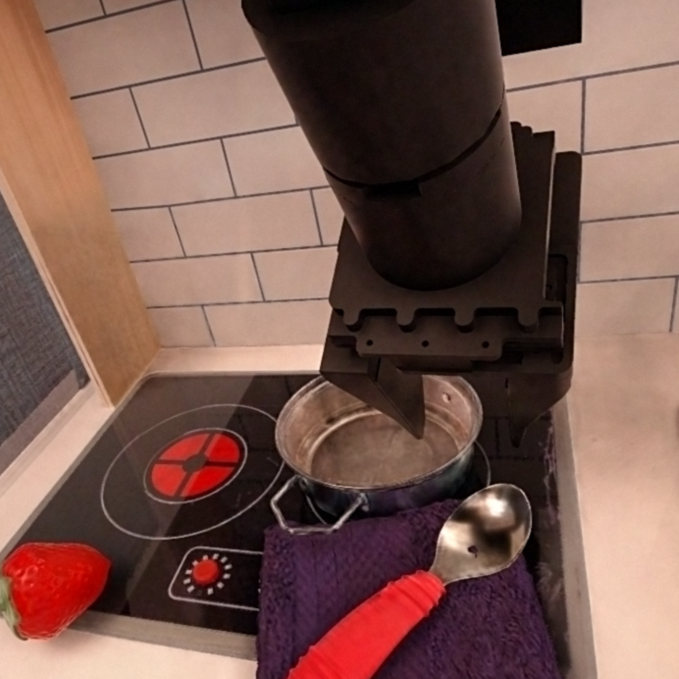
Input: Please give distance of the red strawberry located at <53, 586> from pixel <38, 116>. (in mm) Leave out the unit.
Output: 262
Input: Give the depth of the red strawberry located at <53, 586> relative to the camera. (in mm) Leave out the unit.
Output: 242
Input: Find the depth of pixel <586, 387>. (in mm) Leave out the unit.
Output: 350
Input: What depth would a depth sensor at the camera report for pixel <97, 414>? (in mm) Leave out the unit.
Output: 412
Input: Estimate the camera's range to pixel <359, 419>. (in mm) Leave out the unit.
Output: 350
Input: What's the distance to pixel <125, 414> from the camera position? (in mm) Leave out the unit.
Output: 399
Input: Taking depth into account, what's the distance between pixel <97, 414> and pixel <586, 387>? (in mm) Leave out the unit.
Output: 307
